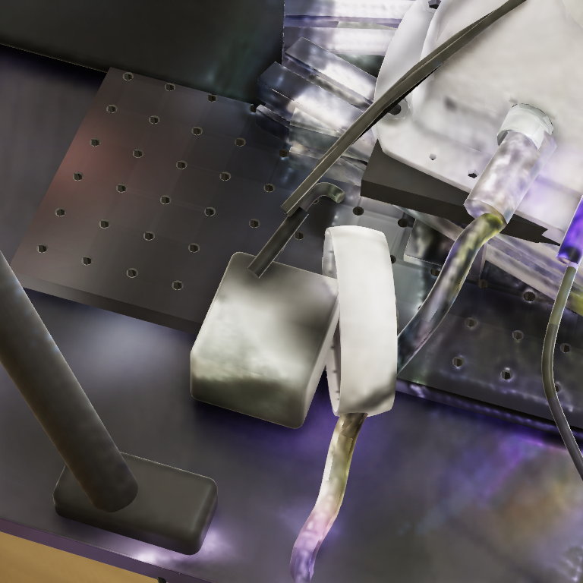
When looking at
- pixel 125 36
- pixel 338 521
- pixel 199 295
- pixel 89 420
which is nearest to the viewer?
pixel 89 420

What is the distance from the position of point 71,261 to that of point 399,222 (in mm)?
177

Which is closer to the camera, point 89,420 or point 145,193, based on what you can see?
point 89,420

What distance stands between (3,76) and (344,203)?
0.217 m

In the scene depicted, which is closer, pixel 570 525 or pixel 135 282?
pixel 570 525

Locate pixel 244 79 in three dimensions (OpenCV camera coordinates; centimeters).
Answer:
(-2.6, -12.0, 103.0)

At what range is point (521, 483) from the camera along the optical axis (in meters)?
0.900

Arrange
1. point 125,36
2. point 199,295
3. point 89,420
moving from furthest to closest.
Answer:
point 125,36 → point 199,295 → point 89,420

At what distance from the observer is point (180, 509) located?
34.00 inches

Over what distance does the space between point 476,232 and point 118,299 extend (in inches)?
7.81

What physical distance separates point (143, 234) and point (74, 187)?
49 millimetres

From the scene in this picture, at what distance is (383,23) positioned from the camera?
1013 mm

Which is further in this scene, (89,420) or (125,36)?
(125,36)

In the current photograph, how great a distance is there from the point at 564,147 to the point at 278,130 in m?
0.174

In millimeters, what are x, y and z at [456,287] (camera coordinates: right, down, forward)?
(77, -2, 844)

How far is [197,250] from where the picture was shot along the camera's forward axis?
0.963m

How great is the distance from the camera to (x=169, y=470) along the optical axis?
2.876 ft

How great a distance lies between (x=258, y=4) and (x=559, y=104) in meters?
0.255

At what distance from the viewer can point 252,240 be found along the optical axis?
96.7cm

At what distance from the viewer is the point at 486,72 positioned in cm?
88.3

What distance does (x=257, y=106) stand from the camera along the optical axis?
102.3 cm

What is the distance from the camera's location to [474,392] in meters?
0.916

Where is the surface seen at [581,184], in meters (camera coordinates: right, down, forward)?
(0.145, -0.053, 0.908)
